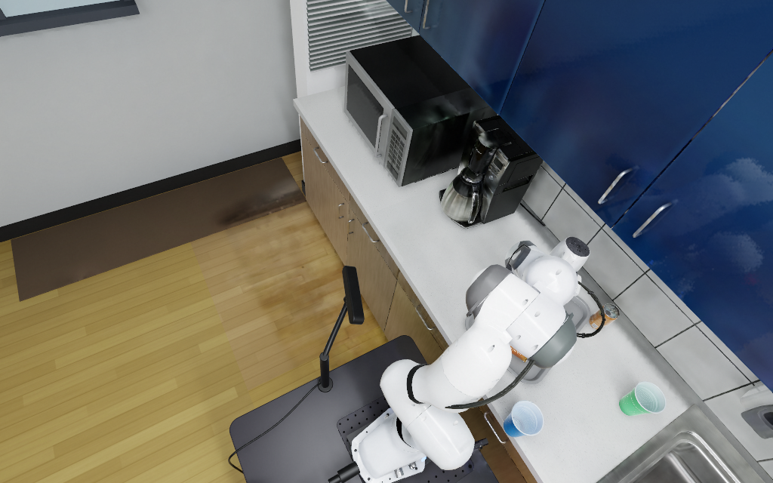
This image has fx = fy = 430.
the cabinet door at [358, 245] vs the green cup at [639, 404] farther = The cabinet door
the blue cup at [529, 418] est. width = 0.12 m
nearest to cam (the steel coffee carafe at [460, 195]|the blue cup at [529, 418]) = The blue cup
